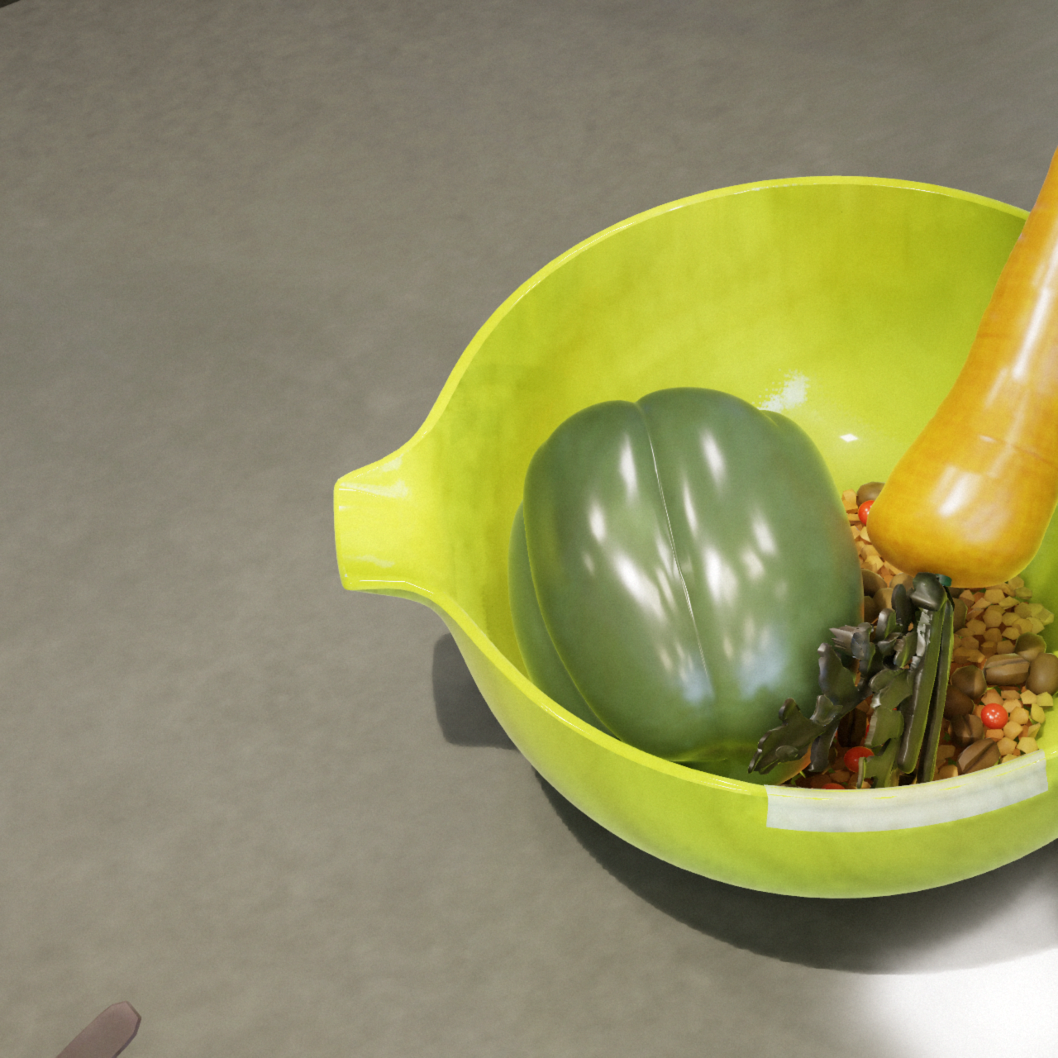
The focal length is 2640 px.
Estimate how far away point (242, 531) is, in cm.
71.2
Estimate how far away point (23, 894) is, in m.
0.643
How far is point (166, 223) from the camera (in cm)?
79.2
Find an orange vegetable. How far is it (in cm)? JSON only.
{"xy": [965, 531], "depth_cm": 59.4}
